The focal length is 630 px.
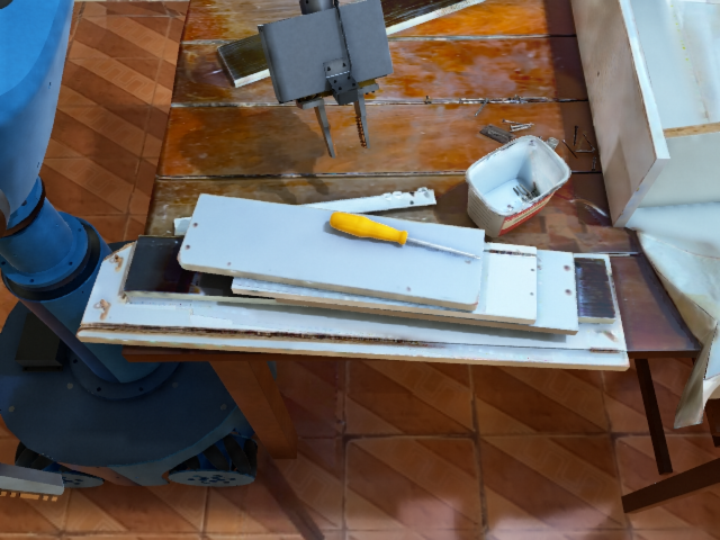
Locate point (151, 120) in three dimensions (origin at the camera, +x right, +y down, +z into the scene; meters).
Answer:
(-0.659, -0.471, 2.000)

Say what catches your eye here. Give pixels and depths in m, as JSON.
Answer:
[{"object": "white drawer slide", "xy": [378, 200], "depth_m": 0.858}, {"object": "yellow handled screwdriver", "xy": [345, 221], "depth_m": 0.731}]

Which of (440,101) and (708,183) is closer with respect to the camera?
(708,183)

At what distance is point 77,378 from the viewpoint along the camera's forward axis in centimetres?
130.9

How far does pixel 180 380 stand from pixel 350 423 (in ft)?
1.43

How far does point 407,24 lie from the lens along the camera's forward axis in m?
1.02

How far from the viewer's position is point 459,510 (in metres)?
1.43

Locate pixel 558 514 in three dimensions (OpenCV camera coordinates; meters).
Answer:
(0.445, 0.549, 1.421)

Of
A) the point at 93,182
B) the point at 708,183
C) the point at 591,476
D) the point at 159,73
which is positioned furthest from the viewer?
the point at 159,73

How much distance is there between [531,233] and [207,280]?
422 millimetres

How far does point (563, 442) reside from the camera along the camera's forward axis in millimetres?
1498

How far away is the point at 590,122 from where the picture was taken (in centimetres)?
92.6

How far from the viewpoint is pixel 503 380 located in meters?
1.57

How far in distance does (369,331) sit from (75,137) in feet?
5.20

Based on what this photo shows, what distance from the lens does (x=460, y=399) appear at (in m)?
1.55

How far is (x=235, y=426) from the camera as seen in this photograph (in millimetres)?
1341

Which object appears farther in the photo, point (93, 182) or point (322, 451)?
point (93, 182)

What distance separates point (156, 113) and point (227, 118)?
3.926ft
